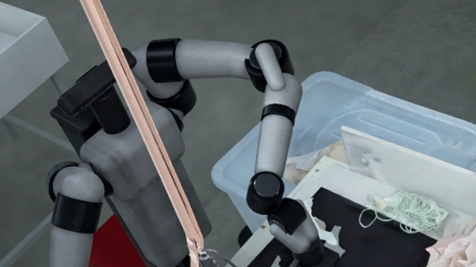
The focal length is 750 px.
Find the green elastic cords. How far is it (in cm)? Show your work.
Location: (431, 218)
Opposite edges: (366, 206), (445, 217)
Size in pixels = √((445 - 366)² + (217 - 206)²) = 80 px
True size ≈ 19.7 cm
Depth = focal length · true size / size in pixels = 750 · 19.7 / 80 = 184.7 cm
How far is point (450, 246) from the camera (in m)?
1.70
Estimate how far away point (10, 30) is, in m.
2.84
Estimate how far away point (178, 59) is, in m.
1.49
